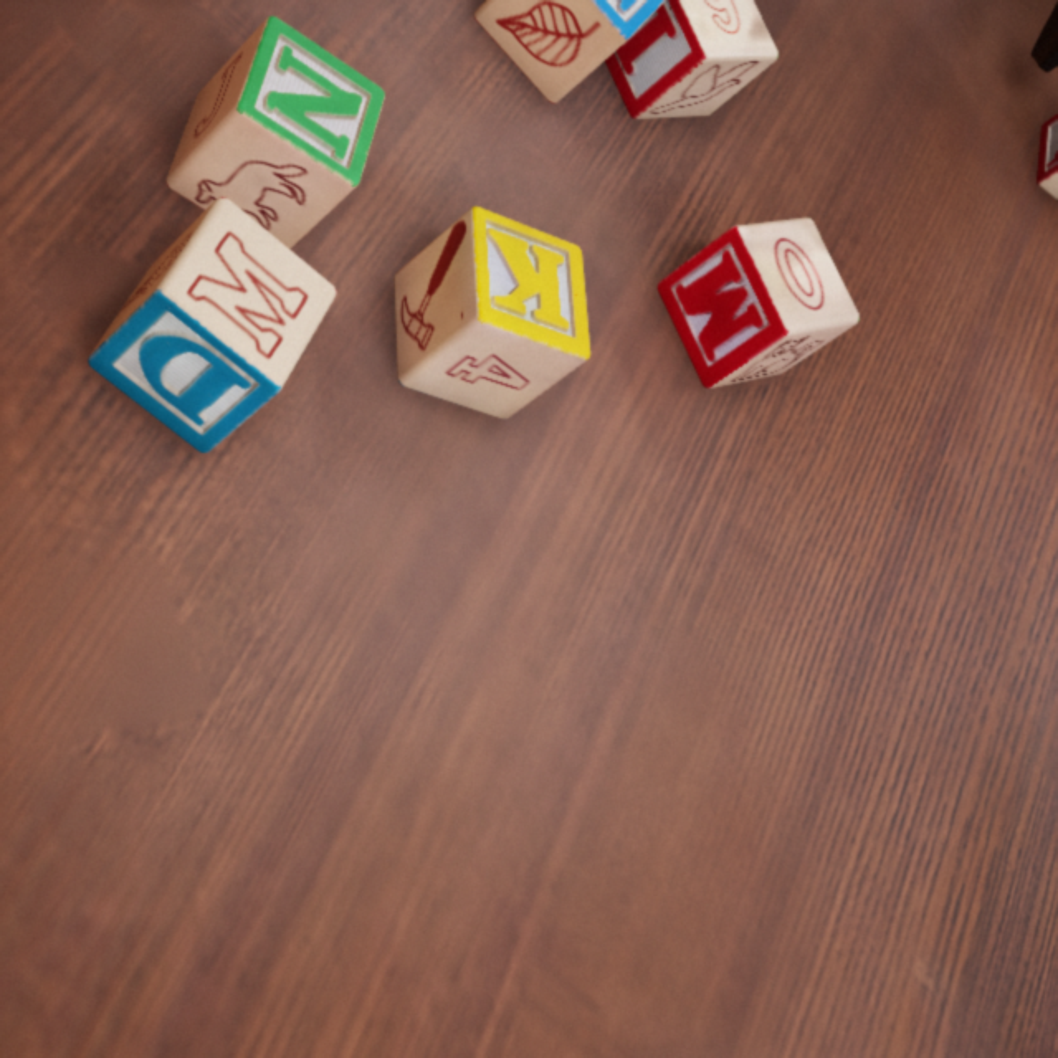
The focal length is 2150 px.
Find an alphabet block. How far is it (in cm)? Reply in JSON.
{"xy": [792, 293], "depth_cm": 51.1}
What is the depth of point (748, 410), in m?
0.53
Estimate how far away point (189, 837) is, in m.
0.38
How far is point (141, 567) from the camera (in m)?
0.40
